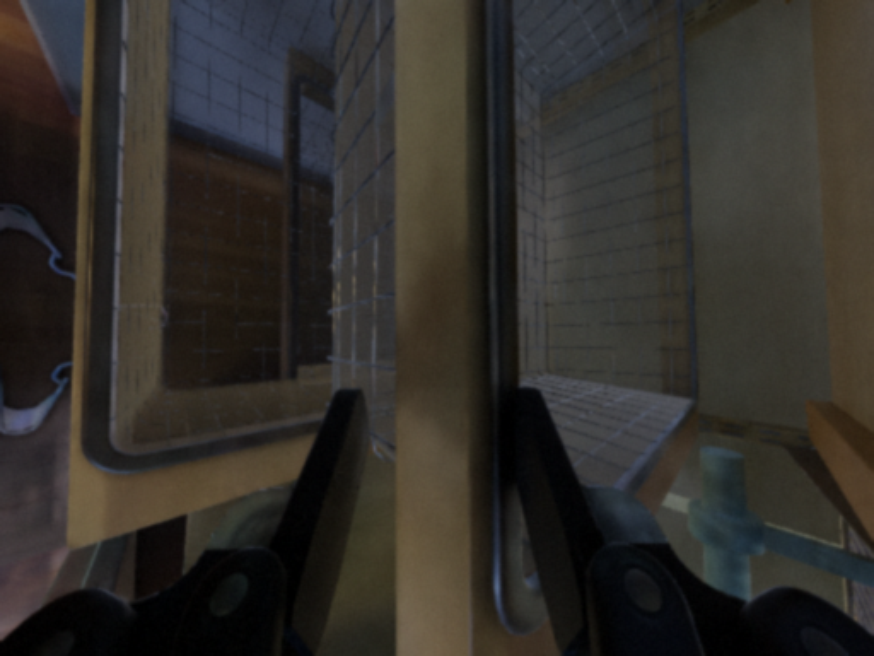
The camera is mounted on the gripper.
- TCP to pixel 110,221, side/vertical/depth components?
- Approximately 205 mm to the left, 29 mm up and 128 mm forward.
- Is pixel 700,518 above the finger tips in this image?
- No.
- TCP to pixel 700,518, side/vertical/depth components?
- Approximately 192 mm to the right, 163 mm down and 49 mm forward.
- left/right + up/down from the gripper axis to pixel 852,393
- Aligning the claw with pixel 852,393 in the end effector's frame takes 392 mm to the right and 128 mm down.
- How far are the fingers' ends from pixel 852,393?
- That's about 436 mm.
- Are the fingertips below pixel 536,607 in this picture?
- No.
